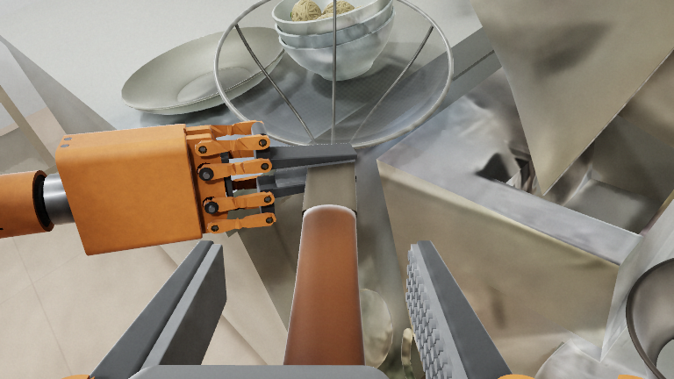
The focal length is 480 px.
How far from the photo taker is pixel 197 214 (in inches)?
13.93

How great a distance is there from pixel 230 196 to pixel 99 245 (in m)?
0.097

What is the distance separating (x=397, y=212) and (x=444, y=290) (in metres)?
0.422

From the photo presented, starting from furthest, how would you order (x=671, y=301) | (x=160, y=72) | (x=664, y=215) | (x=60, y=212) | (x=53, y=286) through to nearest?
(x=53, y=286) > (x=160, y=72) > (x=671, y=301) > (x=664, y=215) > (x=60, y=212)

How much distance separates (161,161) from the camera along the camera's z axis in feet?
1.069

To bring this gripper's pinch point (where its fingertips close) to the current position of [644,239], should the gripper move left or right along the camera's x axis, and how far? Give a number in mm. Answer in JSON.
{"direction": "right", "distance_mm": 240}

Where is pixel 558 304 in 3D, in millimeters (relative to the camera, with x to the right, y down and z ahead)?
(193, 100, 420)

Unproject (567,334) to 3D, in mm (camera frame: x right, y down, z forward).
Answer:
(207, 131, 434)

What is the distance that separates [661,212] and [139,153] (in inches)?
15.24

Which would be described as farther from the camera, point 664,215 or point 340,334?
point 664,215

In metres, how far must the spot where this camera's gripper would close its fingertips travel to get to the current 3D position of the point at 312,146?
0.232

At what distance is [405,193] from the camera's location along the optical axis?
506 millimetres

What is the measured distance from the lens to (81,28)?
1.332 meters

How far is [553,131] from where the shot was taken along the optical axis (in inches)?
15.59

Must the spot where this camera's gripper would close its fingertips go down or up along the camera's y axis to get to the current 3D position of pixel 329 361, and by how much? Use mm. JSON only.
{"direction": "down", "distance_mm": 50}

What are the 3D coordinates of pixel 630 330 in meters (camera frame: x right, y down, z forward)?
(0.221, 0.106, 0.364)

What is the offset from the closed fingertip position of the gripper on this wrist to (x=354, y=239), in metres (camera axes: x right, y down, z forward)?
(0.018, 0.006, 0.138)

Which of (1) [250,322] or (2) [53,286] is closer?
(1) [250,322]

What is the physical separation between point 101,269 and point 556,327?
170.2 cm

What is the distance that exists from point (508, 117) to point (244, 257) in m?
0.363

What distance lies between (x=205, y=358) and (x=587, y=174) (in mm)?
1138

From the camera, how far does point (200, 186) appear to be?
1.156 feet

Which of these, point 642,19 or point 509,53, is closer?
point 642,19

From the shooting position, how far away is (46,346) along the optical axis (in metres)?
1.528

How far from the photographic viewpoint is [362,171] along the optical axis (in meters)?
0.678

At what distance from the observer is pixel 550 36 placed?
1.235 feet

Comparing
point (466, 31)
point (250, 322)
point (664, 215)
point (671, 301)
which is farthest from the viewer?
point (250, 322)
